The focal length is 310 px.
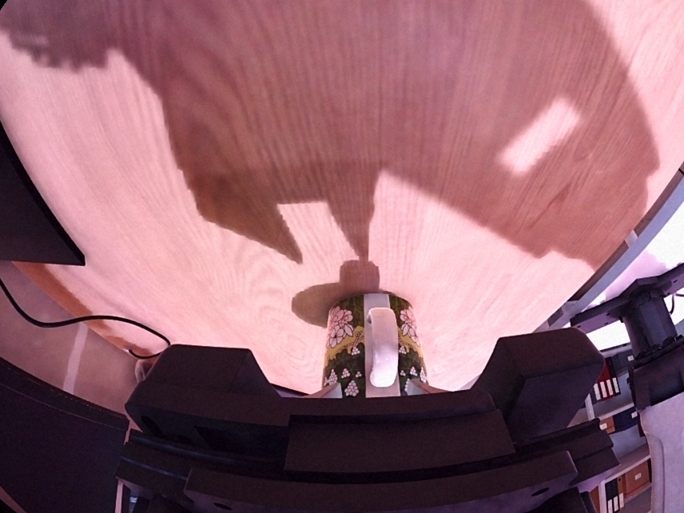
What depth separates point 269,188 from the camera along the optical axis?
14.3 cm

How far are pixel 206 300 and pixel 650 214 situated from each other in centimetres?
203.6

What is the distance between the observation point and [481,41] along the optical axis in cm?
8.1

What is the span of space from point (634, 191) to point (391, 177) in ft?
0.53

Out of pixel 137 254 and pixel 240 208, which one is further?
pixel 137 254

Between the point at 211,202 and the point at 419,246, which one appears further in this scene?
the point at 419,246

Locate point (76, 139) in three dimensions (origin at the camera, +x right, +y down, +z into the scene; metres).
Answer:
(-0.139, -0.060, 0.108)

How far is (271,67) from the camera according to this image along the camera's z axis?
94mm

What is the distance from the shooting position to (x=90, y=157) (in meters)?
0.12

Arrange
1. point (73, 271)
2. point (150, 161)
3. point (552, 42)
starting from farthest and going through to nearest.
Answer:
point (73, 271) → point (150, 161) → point (552, 42)

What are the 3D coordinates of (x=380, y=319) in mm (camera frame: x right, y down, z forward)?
(22, 37, 175)

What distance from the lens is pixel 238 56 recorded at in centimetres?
9.0

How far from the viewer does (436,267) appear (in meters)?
0.20

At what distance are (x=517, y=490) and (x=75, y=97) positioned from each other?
18.7cm

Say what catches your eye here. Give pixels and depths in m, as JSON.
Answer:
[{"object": "black cable", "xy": [65, 322], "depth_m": 0.182}]

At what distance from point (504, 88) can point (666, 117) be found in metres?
0.11

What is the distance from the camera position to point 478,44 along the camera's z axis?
8.2 cm

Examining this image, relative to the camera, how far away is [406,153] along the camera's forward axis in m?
0.12
